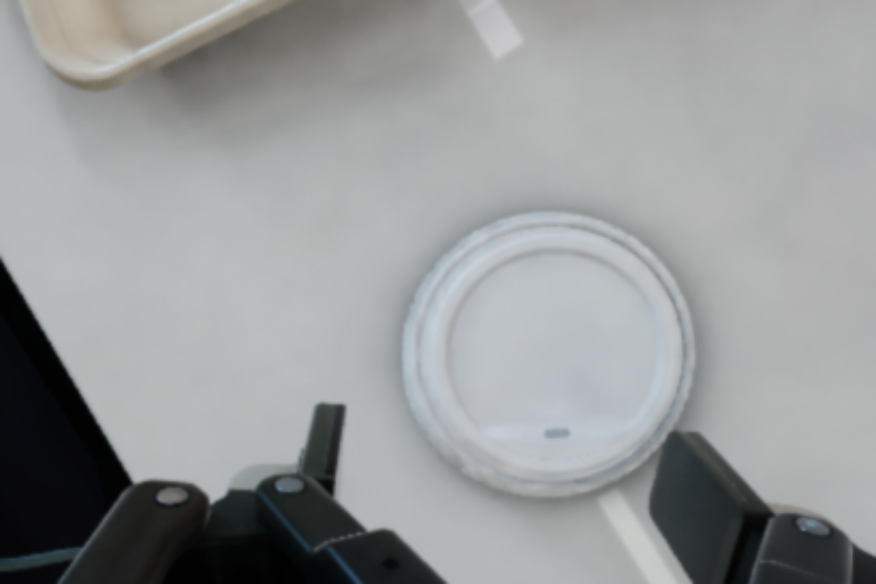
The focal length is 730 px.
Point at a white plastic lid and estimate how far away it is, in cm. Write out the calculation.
Position in the image: (550, 347)
Opposite edges: (402, 354), (693, 354)
Apparent size = 693 - 402 = 291 px
Physical size ≈ 9.0 cm
Depth = focal length · physical size / apparent size = 730 · 9.0 / 291 = 22.6 cm
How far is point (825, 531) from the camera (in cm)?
11.8
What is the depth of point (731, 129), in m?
0.229
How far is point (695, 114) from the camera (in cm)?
23.1
